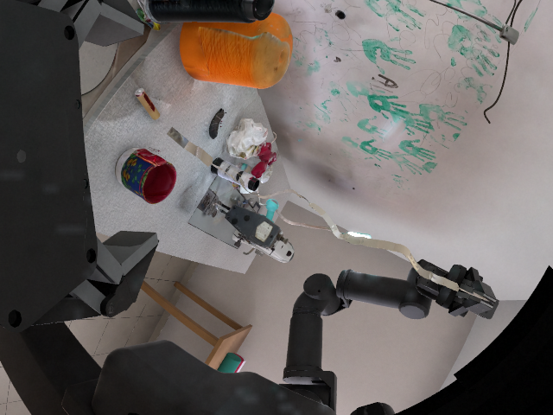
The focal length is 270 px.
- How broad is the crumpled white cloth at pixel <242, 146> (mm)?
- The crumpled white cloth at pixel <242, 146>: about 87 mm.
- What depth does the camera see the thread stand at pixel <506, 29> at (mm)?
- Depth: 189 mm.
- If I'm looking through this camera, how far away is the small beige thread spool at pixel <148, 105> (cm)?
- It's 41.5 cm away.
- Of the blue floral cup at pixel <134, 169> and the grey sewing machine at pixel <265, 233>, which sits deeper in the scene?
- The grey sewing machine is further.
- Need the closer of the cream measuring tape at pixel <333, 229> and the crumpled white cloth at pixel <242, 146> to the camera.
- That's the cream measuring tape.
